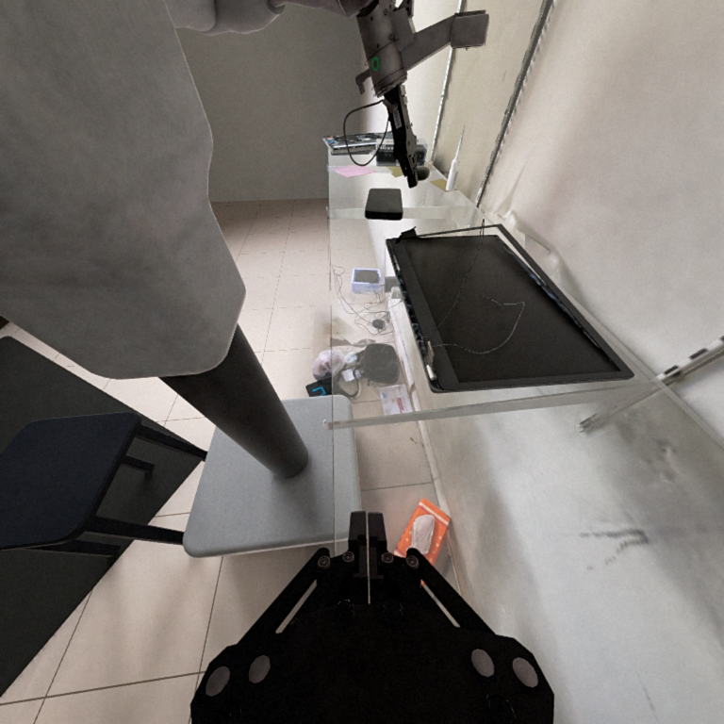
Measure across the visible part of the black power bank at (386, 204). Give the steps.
Actual span ≈ 8.1 cm
Edges: (365, 204), (402, 204)
Span in pixels = 402 − 365 = 37 px
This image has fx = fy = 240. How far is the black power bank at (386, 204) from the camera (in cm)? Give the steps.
Depth = focal length × actual span ÷ span in pixels = 240 × 8.1 ÷ 37 = 52.5 cm
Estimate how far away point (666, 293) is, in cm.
25.3
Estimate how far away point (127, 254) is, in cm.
16.2
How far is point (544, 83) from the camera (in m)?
0.379
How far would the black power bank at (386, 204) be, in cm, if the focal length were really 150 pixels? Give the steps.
Depth = focal length × actual span ÷ span in pixels = 150 × 8.1 ÷ 37 = 32.8 cm
